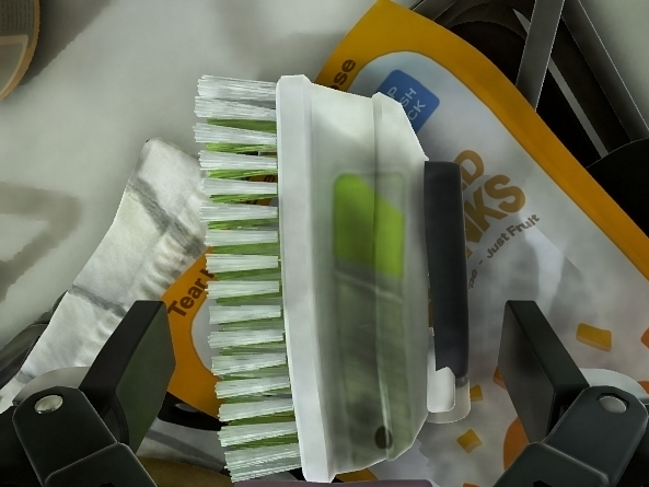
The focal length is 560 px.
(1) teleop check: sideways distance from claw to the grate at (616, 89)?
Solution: right 9.2 cm
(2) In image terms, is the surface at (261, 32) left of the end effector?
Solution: yes
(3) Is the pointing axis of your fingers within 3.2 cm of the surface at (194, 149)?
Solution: no
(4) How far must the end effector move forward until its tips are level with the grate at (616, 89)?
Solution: 5.6 cm
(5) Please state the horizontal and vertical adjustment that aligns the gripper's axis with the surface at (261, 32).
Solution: left 2.6 cm; up 6.6 cm
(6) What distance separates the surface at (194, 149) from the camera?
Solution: 19.8 cm
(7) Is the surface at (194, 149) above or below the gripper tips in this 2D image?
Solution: above
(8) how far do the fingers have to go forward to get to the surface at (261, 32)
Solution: 6.2 cm
